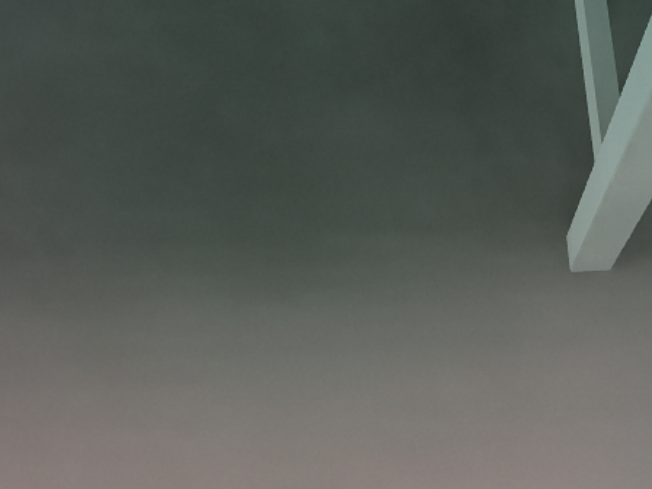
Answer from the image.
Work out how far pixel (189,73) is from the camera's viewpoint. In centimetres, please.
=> about 110.6 centimetres
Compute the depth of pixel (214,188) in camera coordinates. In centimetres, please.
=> about 105.7 centimetres
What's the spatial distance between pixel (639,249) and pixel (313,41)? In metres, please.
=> about 0.427 metres
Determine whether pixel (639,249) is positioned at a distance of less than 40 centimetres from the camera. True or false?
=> false
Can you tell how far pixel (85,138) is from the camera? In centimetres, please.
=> about 109.6 centimetres
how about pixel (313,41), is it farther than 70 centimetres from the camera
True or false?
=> true
